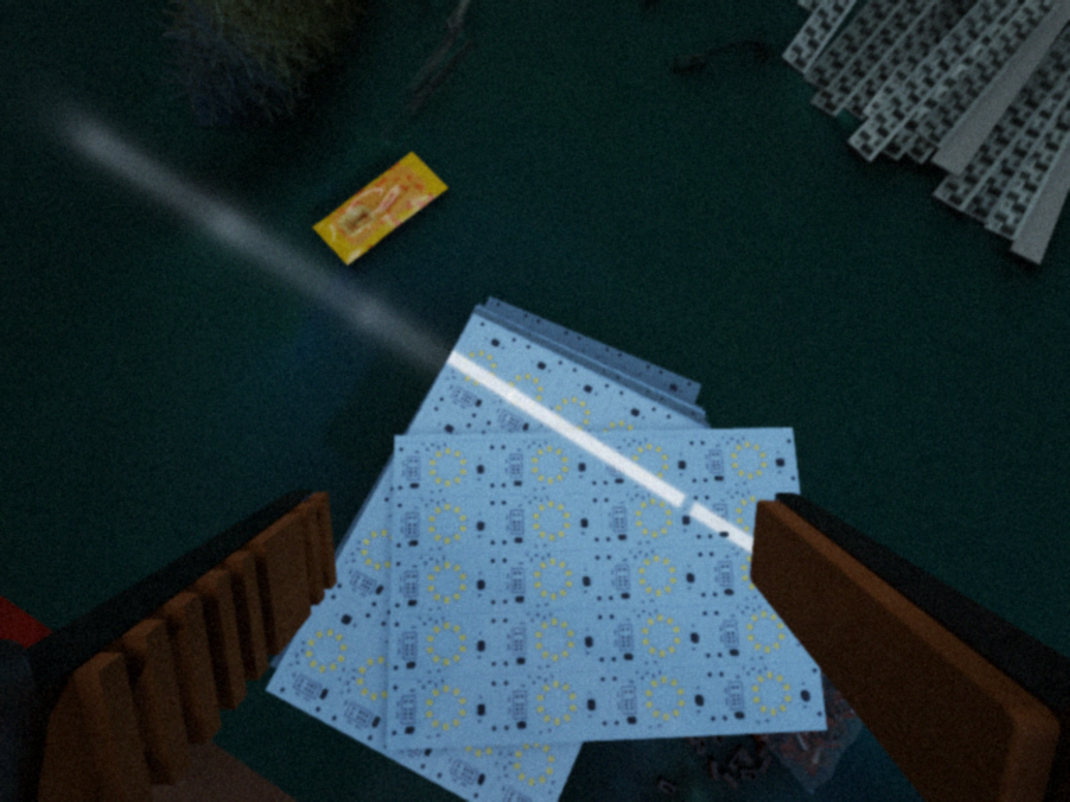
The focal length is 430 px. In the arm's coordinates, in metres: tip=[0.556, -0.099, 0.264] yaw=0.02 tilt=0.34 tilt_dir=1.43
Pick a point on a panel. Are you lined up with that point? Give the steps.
Panel: pixel (337, 666)
Where the gripper would land: (526, 486)
Offset right in the image ~ -0.102 m
Offset up in the image ~ -0.098 m
Image right, in the arm's axes = (cos(yaw), sin(yaw)) = (cos(0.02), sin(0.02)) = (1.000, 0.020)
Image up, in the arm's axes = (-sin(yaw), cos(yaw)) = (-0.020, 1.000)
Move = offset right * image right + offset up * image up = -0.102 * (1.000, 0.020) + (-0.098) * (-0.020, 1.000) = (-0.100, -0.100) m
New position = tip + move = (0.556, -0.099) + (-0.100, -0.100) = (0.456, -0.199) m
Distance to move = sqrt((-0.100)**2 + (-0.100)**2) = 0.141 m
Lined up (within 0.02 m)? 0.141 >= 0.02, so no
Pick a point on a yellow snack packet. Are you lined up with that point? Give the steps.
Yellow snack packet: pixel (390, 202)
Where the gripper would land: (526, 486)
Offset right in the image ~ -0.121 m
Offset up in the image ~ 0.240 m
Image right, in the arm's axes = (cos(yaw), sin(yaw)) = (cos(0.02), sin(0.02)) = (1.000, 0.020)
Image up, in the arm's axes = (-sin(yaw), cos(yaw)) = (-0.020, 1.000)
Move = offset right * image right + offset up * image up = -0.121 * (1.000, 0.020) + 0.240 * (-0.020, 1.000) = (-0.126, 0.238) m
New position = tip + move = (0.556, -0.099) + (-0.126, 0.238) = (0.430, 0.139) m
Distance to move = sqrt((-0.126)**2 + 0.238**2) = 0.269 m
Lined up (within 0.02 m)? 0.269 >= 0.02, so no
